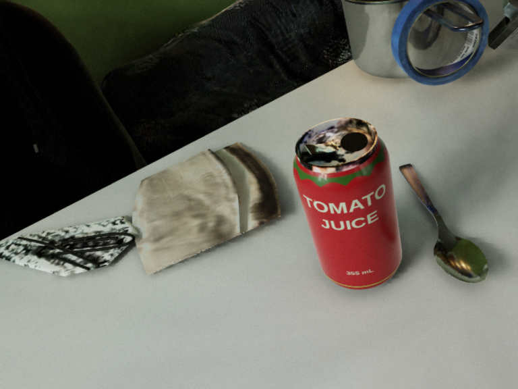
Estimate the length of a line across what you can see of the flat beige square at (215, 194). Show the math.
True span ≈ 15.2 cm
Edge pixels: (138, 229), (269, 171)
Span in pixels = √((269 - 138)² + (229 - 171)²) = 143 px
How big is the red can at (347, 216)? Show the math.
True span ≈ 12.9 cm
Edge pixels: (335, 118), (357, 289)
Span in pixels = √((357 - 335)² + (289 - 118)²) = 172 px
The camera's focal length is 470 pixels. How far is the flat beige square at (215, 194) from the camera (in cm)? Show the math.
Depth = focal length · true span / span in pixels = 470 · 15.2 / 143 = 50.0 cm
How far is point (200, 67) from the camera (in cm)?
96.2
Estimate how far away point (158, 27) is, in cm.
109.6
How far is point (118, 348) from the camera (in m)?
0.39
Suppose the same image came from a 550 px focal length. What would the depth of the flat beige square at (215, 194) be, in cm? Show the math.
Depth = focal length · true span / span in pixels = 550 · 15.2 / 143 = 58.5 cm
